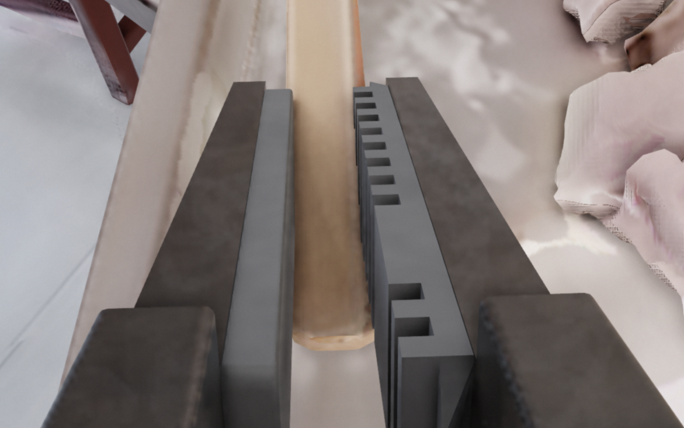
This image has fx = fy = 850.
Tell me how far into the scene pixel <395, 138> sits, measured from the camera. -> 77 mm
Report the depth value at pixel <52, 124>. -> 1057 mm
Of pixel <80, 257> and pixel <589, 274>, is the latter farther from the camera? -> no
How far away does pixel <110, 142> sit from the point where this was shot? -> 1045 mm
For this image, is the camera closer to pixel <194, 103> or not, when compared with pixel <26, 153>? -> yes
